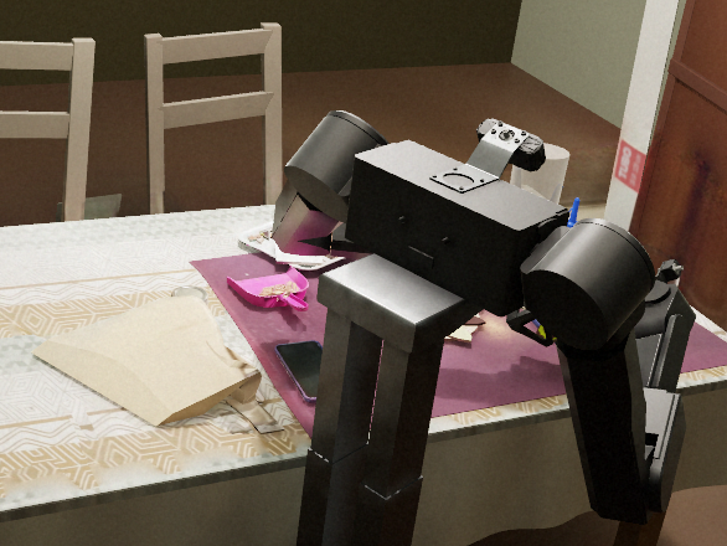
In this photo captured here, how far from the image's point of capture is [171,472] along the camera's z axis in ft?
5.565

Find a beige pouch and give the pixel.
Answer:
(189, 369)

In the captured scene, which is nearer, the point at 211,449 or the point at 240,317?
the point at 211,449

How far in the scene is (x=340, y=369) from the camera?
1509 millimetres

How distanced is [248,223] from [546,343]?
735 millimetres

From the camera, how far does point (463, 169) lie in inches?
59.36

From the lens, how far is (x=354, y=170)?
1518mm

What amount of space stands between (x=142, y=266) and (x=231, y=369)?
46.0 centimetres

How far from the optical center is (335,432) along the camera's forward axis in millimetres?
1549

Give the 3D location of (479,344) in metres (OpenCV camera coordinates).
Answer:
(0.205, 0.126, 2.110)

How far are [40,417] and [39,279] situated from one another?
42.2cm

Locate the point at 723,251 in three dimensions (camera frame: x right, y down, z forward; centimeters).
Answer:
(108.9, -6.6, 359.4)

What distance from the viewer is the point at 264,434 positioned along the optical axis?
1.800 m

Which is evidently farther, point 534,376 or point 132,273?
point 132,273

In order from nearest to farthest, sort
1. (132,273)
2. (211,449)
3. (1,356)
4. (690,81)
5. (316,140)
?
(316,140)
(211,449)
(1,356)
(132,273)
(690,81)

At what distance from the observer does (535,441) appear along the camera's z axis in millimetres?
1967

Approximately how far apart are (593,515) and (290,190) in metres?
1.514

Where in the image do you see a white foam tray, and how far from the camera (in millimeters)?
[243, 236], 2345 millimeters

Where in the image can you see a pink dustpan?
(297, 302)

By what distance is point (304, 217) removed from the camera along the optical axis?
1.735 m
